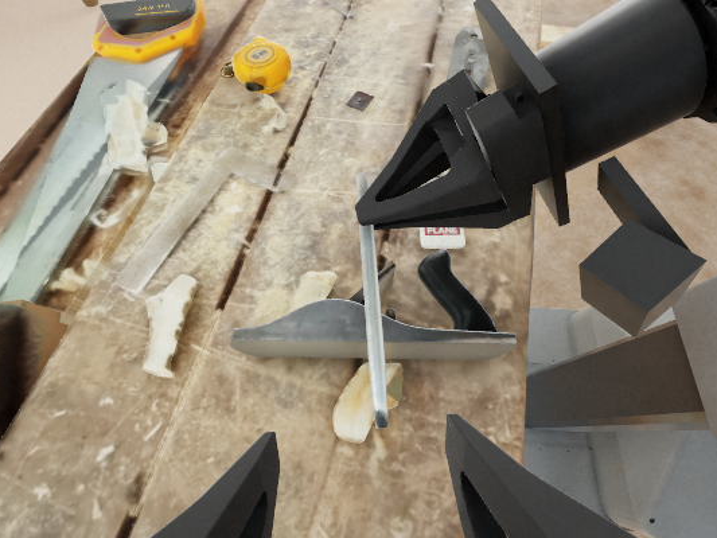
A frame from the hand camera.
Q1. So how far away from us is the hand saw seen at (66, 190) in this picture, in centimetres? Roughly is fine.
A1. 41 centimetres or so.

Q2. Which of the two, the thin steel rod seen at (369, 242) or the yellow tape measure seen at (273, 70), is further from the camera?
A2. My answer is the yellow tape measure.

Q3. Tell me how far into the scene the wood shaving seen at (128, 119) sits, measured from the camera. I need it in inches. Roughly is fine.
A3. I'd estimate 17 inches.

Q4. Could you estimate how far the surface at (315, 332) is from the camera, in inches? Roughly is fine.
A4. Roughly 10 inches from the viewpoint.

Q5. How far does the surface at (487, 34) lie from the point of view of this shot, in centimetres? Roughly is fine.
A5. Depth: 15 centimetres.

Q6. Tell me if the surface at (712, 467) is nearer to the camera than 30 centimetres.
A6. No.

